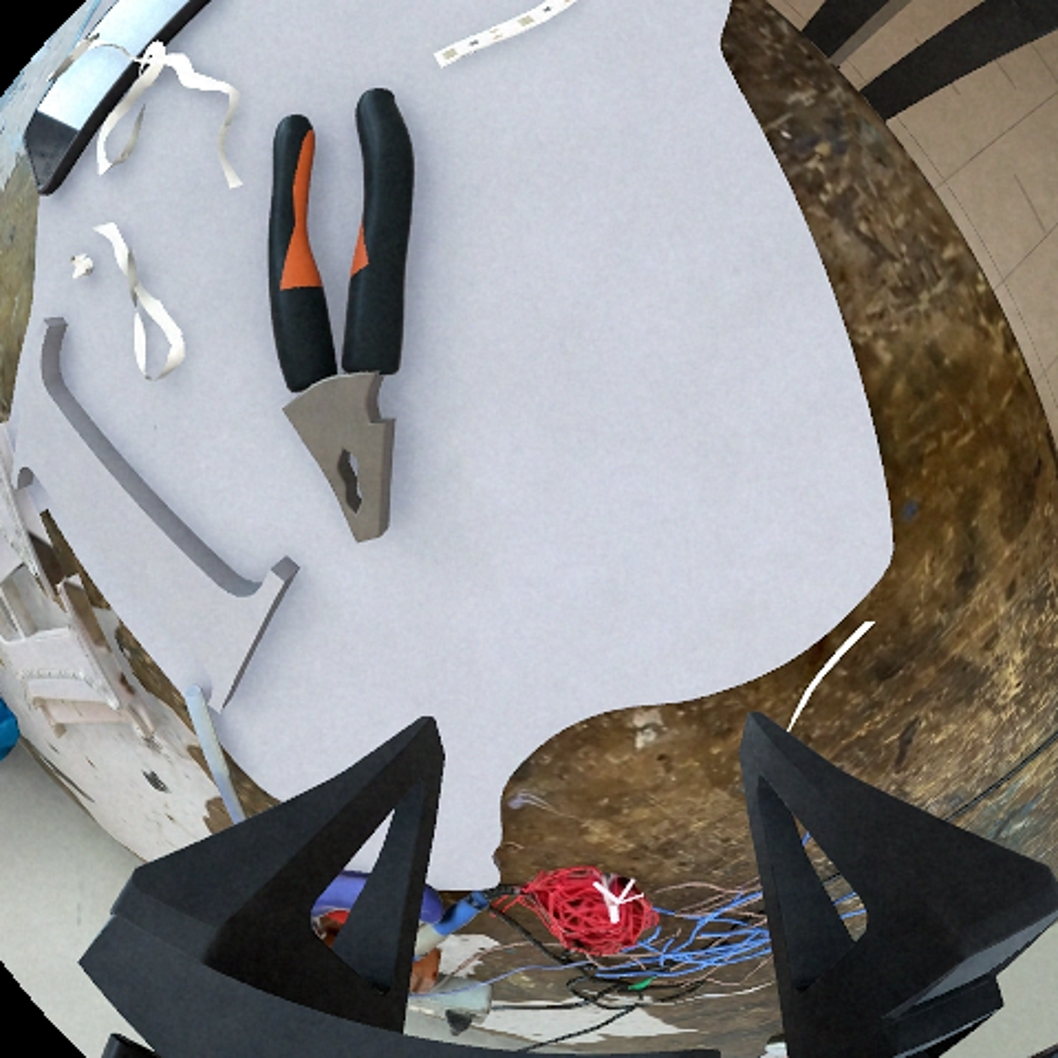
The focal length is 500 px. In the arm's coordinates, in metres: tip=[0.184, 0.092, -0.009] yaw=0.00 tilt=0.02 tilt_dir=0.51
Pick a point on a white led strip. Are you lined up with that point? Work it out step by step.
White led strip: pixel (477, 45)
Spot straight below the gripper: (587, 570)
Offset right in the picture: about -0.035 m
Offset up in the picture: about 0.201 m
Picture right, in the arm's axes = (cos(yaw), sin(yaw)) = (cos(0.00), sin(0.00)) = (1.000, 0.000)
Picture up, in the arm's axes = (-sin(yaw), cos(yaw)) = (0.000, 1.000)
Move = offset right * picture right + offset up * picture up = -0.035 * (1.000, 0.000) + 0.201 * (0.000, 1.000) = (-0.035, 0.201) m
New position = tip + move = (0.184, 0.092) + (-0.035, 0.201) = (0.149, 0.293) m
Length of the move = sqrt((-0.035)^2 + 0.201^2) = 0.204 m
Lined up (within 0.02 m)? 0.204 >= 0.02, so no
